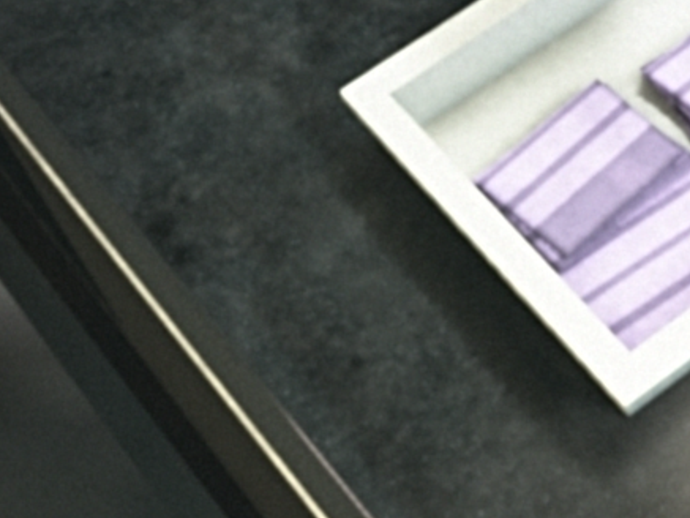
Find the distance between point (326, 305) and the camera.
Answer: 94.3 cm, roughly.
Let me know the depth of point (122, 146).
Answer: It's about 103.4 cm away.
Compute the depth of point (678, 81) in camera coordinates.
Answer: It's about 95.6 cm away.
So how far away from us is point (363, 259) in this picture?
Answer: It's 95.6 cm away.
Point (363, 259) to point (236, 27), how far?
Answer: Somewhere around 22.3 cm.
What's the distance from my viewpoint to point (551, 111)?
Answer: Somewhere near 98.3 cm.
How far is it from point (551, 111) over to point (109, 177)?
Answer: Looks like 30.4 cm.
